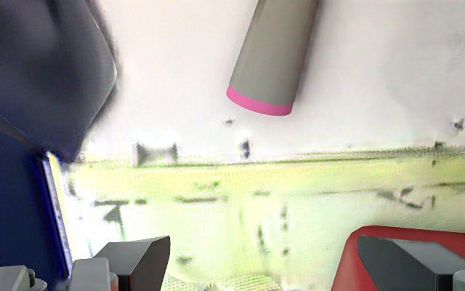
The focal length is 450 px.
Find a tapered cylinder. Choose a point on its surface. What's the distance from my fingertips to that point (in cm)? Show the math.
Where the fingertips would meet: at (263, 242), depth ≈ 15.8 cm
Tapered cylinder: at (285, 48), depth ≈ 31.5 cm
Forward = object depth − fingertip depth = 31.5 − 15.8 = 15.7 cm
Right of the fingertips ≈ 2.6 cm
Down from the fingertips ≈ -10.2 cm
Straight-line distance = √(forward² + right² + down²) = √(15.7² + 2.6² + (-10.2)²) = 18.9 cm
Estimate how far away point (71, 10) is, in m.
0.354
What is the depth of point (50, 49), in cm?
34.5
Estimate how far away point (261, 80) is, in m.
0.323
